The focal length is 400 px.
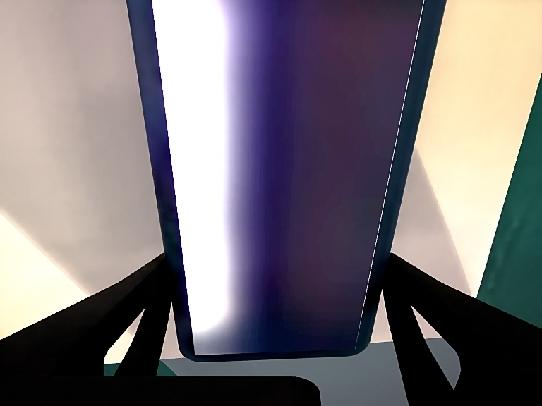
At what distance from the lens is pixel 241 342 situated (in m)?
0.166

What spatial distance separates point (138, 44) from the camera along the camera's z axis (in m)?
0.104

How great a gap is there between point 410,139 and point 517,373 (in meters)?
0.069

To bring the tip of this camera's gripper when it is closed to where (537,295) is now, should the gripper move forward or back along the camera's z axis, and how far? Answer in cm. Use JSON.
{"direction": "forward", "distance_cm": 6.3}

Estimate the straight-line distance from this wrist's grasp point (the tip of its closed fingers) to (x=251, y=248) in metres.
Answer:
0.022

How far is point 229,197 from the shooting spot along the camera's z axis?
0.423 feet

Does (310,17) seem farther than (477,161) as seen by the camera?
No

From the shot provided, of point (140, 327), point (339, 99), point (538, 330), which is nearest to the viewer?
point (538, 330)

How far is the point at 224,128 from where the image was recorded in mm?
117

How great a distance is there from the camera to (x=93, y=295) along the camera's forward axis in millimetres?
111

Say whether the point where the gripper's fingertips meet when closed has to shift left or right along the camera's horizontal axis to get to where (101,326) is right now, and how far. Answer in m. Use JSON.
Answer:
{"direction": "left", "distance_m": 0.044}

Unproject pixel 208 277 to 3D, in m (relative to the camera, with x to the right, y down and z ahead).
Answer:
(-0.023, 0.027, 0.146)

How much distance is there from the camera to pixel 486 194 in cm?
18.1

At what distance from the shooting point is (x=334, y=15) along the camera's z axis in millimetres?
103

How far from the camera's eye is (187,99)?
0.112m

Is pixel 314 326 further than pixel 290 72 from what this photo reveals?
Yes

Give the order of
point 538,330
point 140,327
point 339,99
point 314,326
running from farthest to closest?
point 314,326 → point 140,327 → point 339,99 → point 538,330

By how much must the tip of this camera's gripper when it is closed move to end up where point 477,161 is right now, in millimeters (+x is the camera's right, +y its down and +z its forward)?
(86, -43, 14)

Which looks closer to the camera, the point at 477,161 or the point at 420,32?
the point at 420,32

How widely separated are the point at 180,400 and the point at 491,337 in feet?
0.221

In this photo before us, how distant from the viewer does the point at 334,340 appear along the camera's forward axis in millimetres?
169

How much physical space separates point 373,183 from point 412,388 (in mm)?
67

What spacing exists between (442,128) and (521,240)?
0.082 m

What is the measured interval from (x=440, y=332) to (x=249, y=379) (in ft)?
0.195

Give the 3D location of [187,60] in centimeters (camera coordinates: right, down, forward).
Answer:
(-2.2, -3.8, 10.6)

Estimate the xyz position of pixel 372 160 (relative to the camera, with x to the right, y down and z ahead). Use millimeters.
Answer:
(32, -13, 125)

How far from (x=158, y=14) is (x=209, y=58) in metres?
0.016
